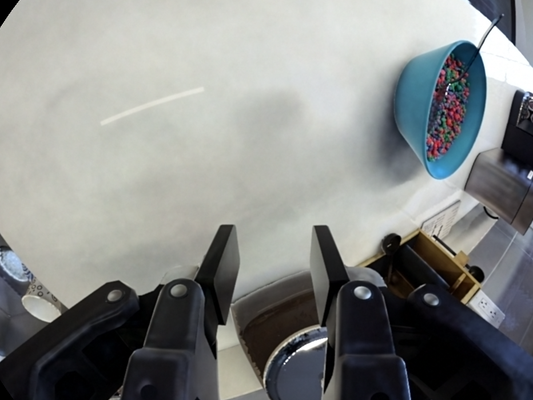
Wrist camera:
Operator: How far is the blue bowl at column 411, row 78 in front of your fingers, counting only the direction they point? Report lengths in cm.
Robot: 13.3
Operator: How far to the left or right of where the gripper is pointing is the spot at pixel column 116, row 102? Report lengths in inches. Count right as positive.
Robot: -4.5
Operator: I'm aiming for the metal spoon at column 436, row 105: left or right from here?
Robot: right
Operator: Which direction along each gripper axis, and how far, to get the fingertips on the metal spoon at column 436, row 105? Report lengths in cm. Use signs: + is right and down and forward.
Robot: 17.4, -8.0, 13.2
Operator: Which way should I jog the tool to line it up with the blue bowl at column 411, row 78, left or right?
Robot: right
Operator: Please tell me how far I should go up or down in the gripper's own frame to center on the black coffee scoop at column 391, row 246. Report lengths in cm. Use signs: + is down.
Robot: 17.1
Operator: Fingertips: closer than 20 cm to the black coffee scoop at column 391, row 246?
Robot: No.
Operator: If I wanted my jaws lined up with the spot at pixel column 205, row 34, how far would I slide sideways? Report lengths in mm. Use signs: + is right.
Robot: -50
